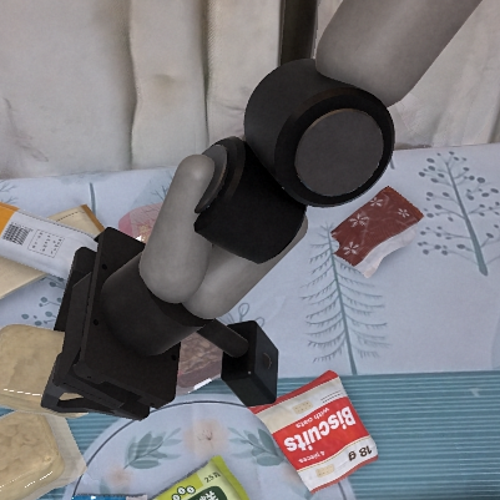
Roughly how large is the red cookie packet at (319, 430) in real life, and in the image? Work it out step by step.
True span ≈ 6.3 cm
Edge pixels: (282, 451), (355, 411)
Apparent span = sqrt((355 - 282)^2 + (451 - 411)^2) = 83 px
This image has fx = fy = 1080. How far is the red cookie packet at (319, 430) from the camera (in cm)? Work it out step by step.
Distance = focal length * true span / apparent span = 1080 * 6.3 / 83 = 82.0 cm
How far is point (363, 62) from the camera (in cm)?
52.3
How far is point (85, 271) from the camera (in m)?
0.68
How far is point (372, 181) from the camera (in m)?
0.55
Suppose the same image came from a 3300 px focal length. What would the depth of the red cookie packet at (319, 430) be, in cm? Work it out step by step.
Distance = focal length * true span / apparent span = 3300 * 6.3 / 83 = 250.5 cm
